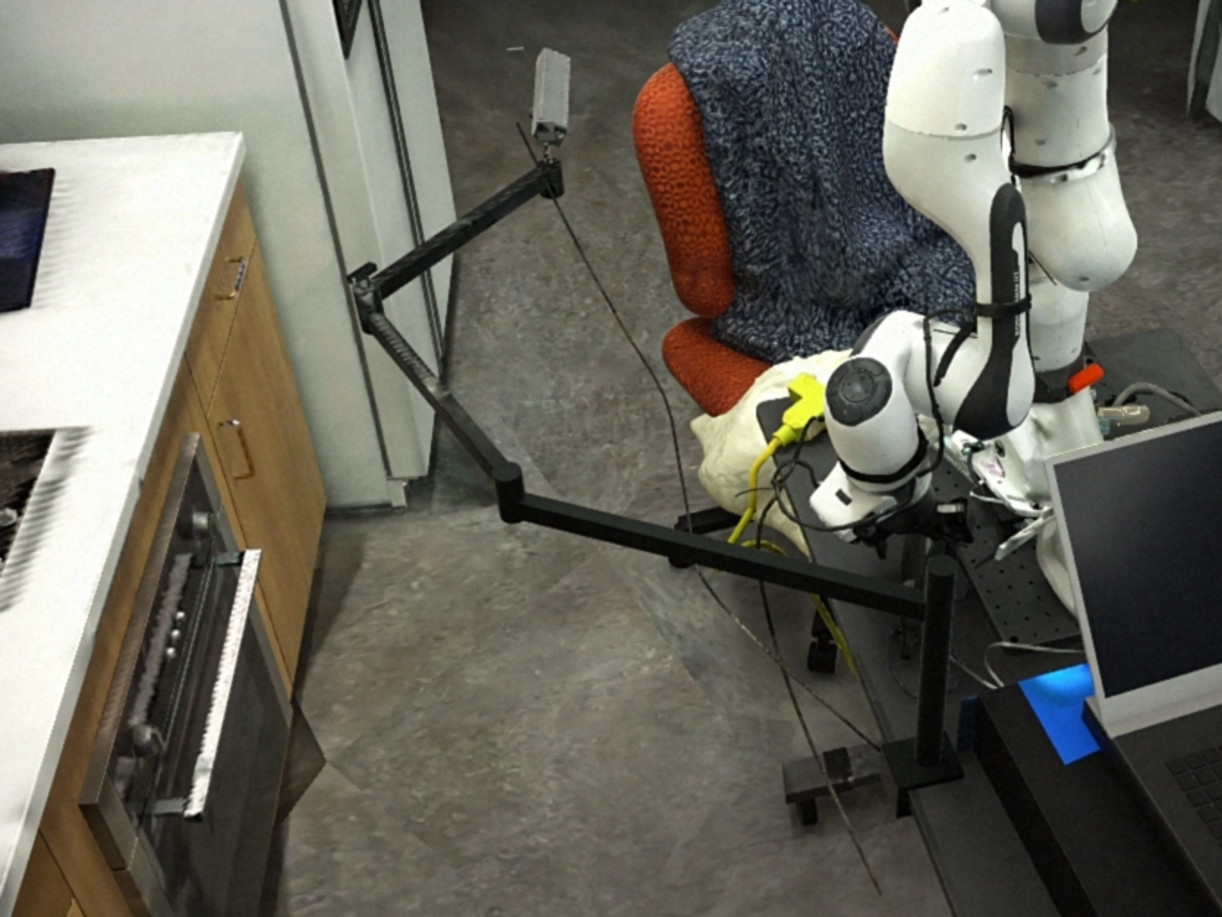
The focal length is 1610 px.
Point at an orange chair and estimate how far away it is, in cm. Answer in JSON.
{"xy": [706, 238], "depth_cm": 249.4}
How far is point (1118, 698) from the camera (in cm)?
155.9
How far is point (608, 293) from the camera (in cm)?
360.0
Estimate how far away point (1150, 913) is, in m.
1.440
